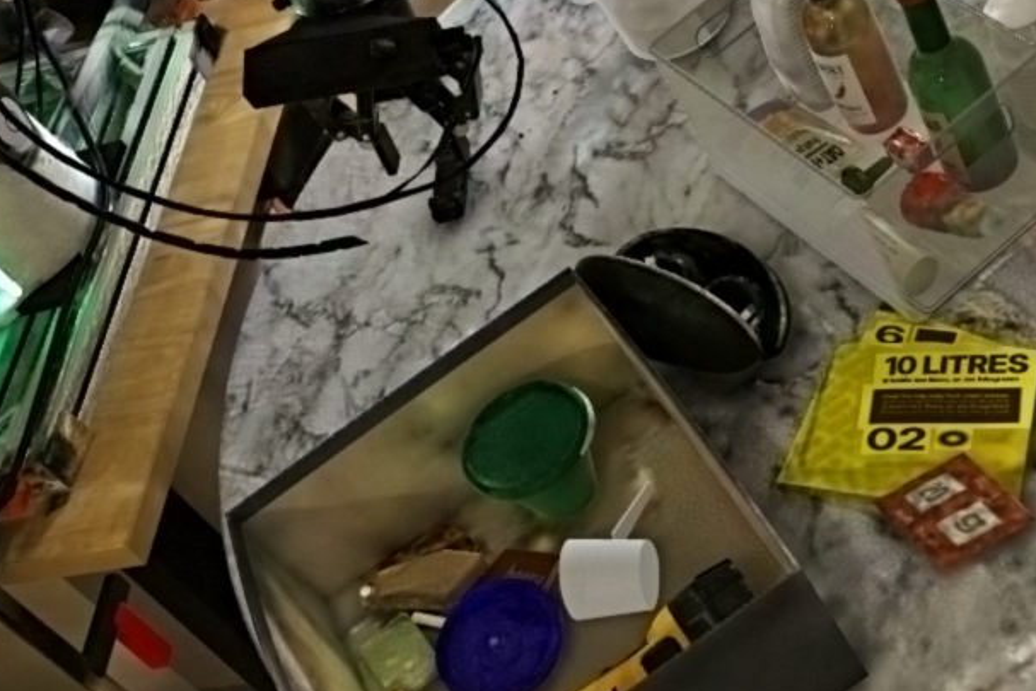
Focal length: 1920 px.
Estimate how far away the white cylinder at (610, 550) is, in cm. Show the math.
Physical size ≈ 5.8 cm
Edge pixels: (559, 556), (653, 546)
Apparent size = √((653 - 559)² + (556 - 546)²) = 95 px
Depth = focal length × physical size / apparent size = 1920 × 5.8 / 95 = 117.2 cm
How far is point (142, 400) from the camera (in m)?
1.412
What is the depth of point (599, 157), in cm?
146.8
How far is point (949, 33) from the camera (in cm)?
120.4
